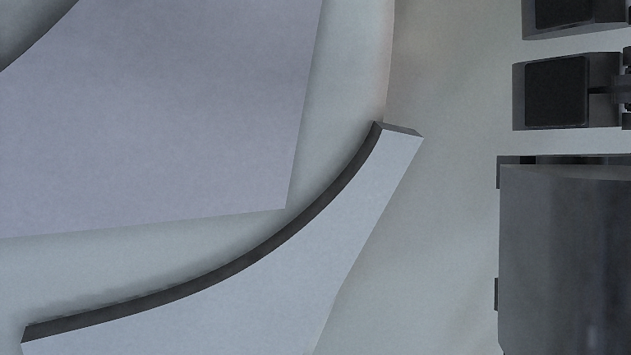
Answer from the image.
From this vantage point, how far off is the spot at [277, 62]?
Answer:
around 175 mm
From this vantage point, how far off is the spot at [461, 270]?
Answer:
around 339 mm
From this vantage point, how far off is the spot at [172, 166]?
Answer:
around 182 mm
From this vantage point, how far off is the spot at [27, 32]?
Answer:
around 157 mm
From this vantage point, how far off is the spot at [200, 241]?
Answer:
around 213 mm
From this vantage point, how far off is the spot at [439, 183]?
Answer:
around 297 mm
